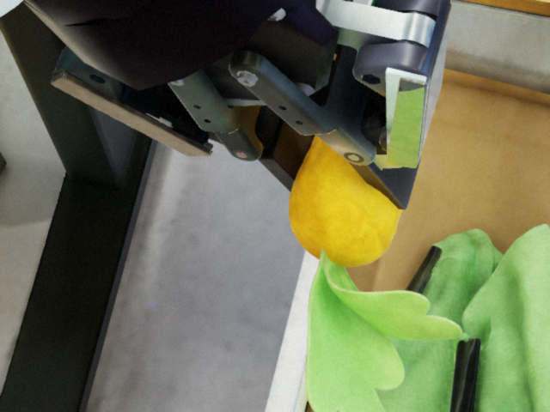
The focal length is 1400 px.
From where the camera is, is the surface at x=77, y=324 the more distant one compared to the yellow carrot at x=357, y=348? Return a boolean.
True

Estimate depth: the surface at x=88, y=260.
~118.9 cm

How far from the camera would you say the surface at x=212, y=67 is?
~42.1 cm

